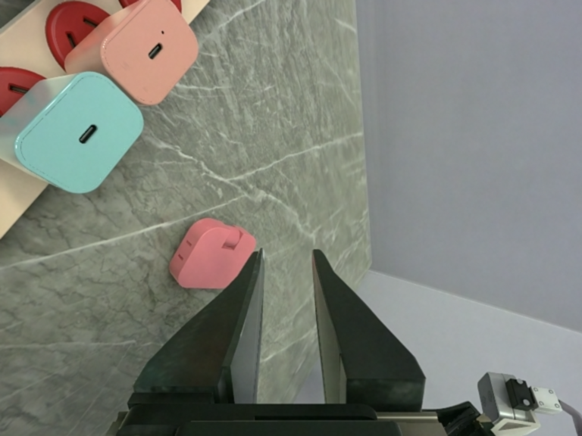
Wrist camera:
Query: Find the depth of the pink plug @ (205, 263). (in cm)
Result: 22.8 cm
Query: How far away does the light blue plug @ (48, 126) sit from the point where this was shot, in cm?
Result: 9.4 cm
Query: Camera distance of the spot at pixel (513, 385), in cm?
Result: 25.9 cm
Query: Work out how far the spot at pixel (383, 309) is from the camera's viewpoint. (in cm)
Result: 63.2 cm
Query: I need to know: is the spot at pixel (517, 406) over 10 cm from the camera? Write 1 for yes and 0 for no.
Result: 1
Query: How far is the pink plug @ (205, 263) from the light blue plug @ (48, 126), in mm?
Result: 150 mm
